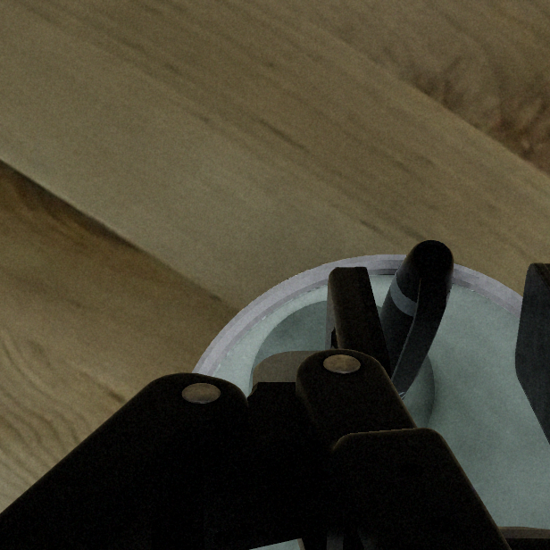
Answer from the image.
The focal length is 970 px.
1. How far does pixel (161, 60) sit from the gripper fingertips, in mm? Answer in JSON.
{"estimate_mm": 154}
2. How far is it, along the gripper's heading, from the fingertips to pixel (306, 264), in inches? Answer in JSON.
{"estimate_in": 4.7}
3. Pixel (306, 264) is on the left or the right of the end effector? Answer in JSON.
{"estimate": "left"}
